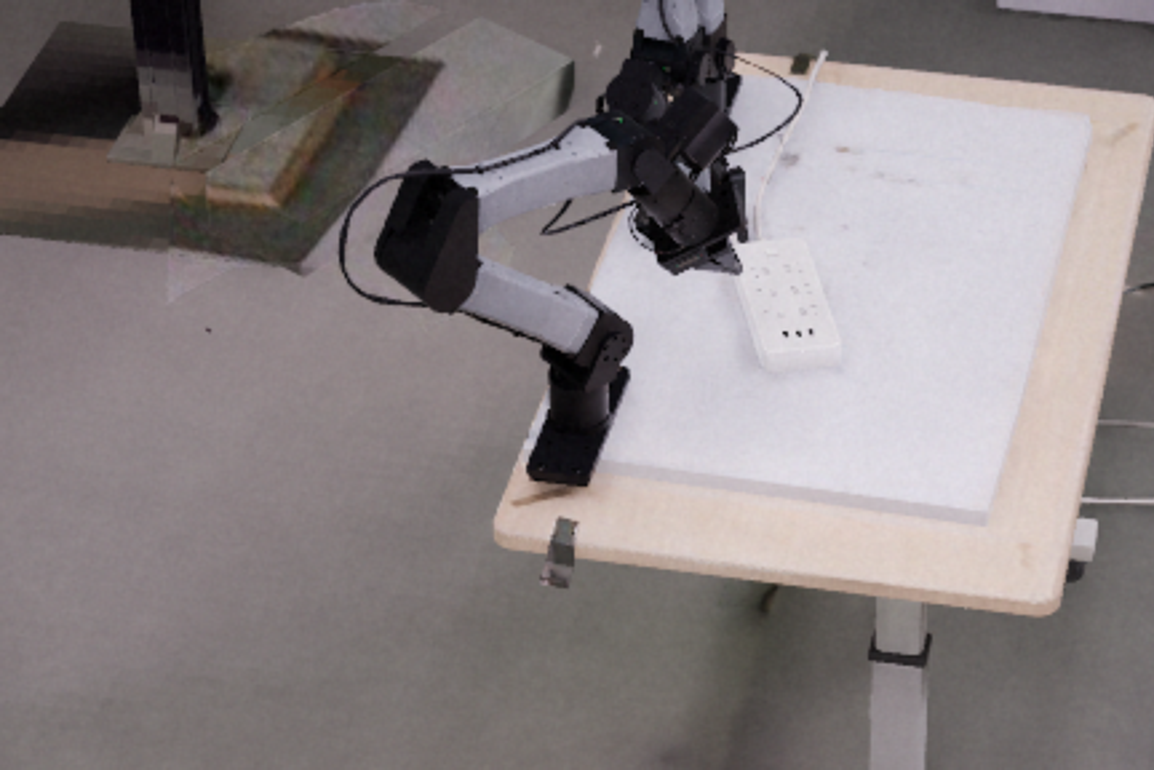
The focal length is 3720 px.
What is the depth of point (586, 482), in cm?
388.9
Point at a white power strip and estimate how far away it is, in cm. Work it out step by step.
Pixel: (800, 335)
Edge pixels: (746, 318), (822, 292)
Size in pixels = sqrt((822 - 746)^2 + (318 - 292)^2) = 80 px
Real size ≈ 9.2 cm
Distance from the camera = focal length * real size / size in pixels = 3720 * 9.2 / 80 = 427.8 cm
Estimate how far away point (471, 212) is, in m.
3.656
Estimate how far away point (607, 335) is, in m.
3.880
